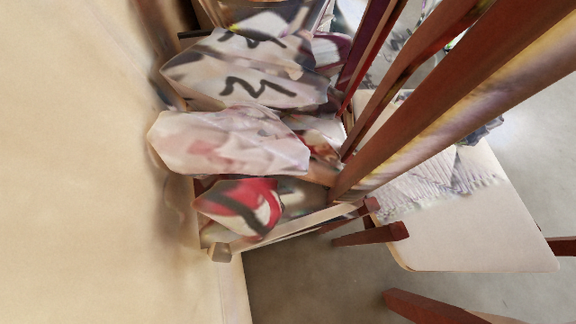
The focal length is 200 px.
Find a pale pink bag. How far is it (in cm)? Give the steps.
Position in the image: (238, 155)
Edges: (153, 146), (297, 137)
Size in pixels = √((297 − 153)² + (146 − 137)²) = 144 px
Real size ≈ 22.5 cm
Distance = focal length × real size ÷ size in pixels = 200 × 22.5 ÷ 144 = 31.2 cm
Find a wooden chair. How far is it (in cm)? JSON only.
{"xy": [440, 228], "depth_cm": 44.9}
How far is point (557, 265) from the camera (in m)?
0.433
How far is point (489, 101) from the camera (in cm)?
11.5
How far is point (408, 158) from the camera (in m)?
0.184
